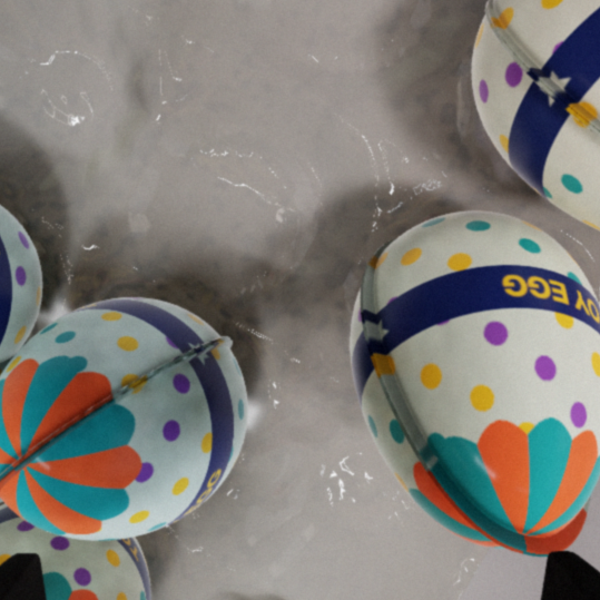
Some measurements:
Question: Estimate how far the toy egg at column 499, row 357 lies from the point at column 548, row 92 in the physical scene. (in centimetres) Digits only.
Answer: 4.4

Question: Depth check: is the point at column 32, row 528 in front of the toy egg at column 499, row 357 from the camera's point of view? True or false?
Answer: false

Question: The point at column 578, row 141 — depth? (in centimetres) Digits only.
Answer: 14.3

